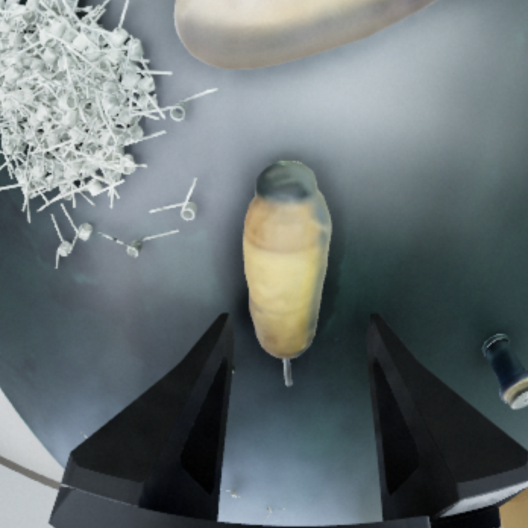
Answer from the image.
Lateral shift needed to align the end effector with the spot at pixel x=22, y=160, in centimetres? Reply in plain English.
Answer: The horizontal offset in the image from the tool tip to the spot at pixel x=22, y=160 is 9.7 cm left.
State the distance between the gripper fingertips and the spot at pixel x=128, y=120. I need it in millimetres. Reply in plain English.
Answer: From the end effector fingertips to the spot at pixel x=128, y=120 it is 89 mm.
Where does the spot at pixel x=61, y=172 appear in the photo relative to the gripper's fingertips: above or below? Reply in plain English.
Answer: In the photo, the spot at pixel x=61, y=172 is above the gripper's fingertips.
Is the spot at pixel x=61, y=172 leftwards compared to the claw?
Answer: yes
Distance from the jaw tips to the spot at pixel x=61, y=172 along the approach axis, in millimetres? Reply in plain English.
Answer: Ignoring sideways offset, the spot at pixel x=61, y=172 is ahead of the fingertips along the tool axis by 7 mm.
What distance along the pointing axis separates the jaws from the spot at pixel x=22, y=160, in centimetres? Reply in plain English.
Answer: The forward offset of the spot at pixel x=22, y=160 from the gripper's fingertips along the gripper's axis is 0.8 cm.
